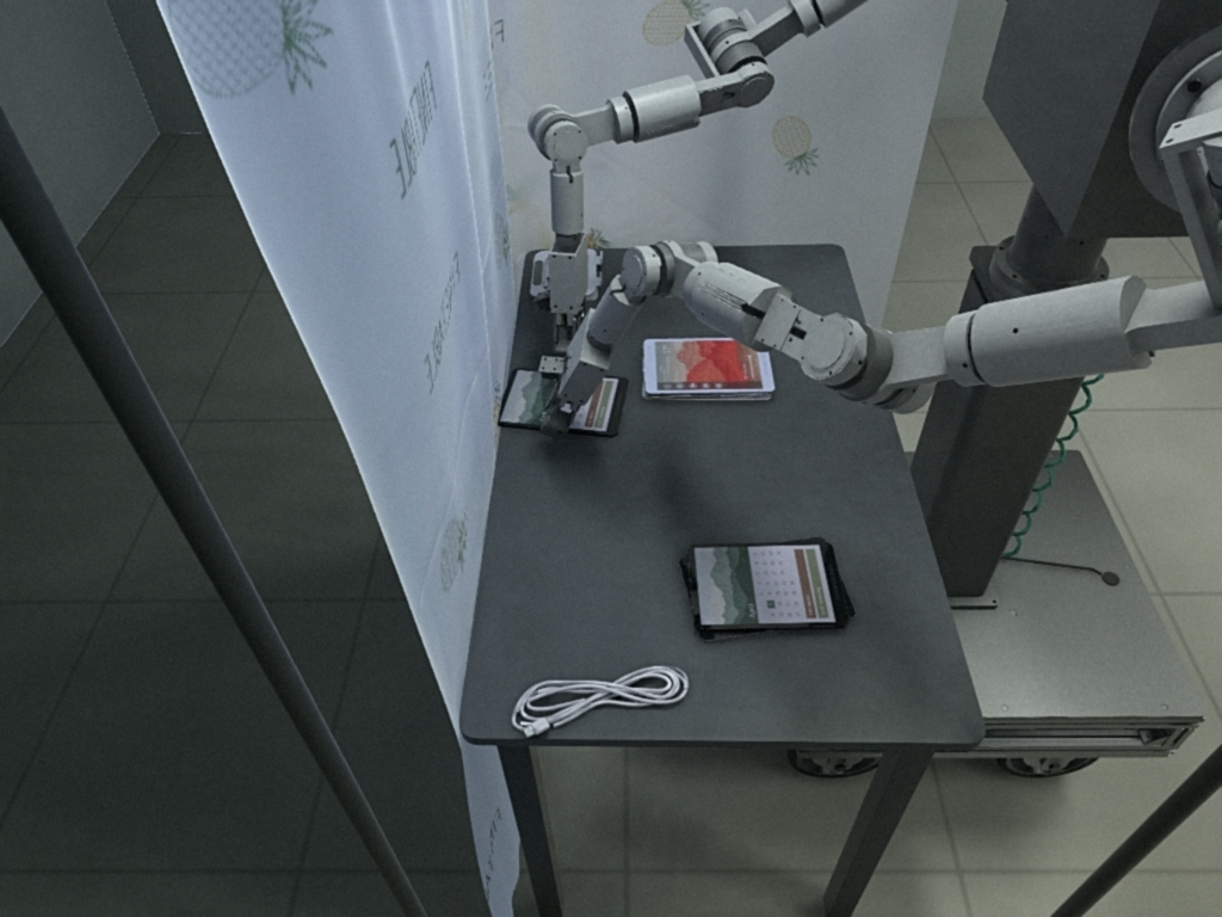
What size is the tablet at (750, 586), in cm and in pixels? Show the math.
Real size ≈ 19.3 cm
Edges: (689, 588), (841, 584)
Size in the image = √((841 − 689)² + (588 − 584)²) = 152 px
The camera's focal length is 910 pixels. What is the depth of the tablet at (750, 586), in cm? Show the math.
Distance = focal length × real size ÷ size in the image = 910 × 19.3 ÷ 152 = 115.5 cm
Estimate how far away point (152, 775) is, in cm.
180.0
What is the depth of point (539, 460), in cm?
134.0
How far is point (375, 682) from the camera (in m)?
1.931
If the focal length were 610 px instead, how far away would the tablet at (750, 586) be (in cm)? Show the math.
Distance = focal length × real size ÷ size in the image = 610 × 19.3 ÷ 152 = 77.5 cm
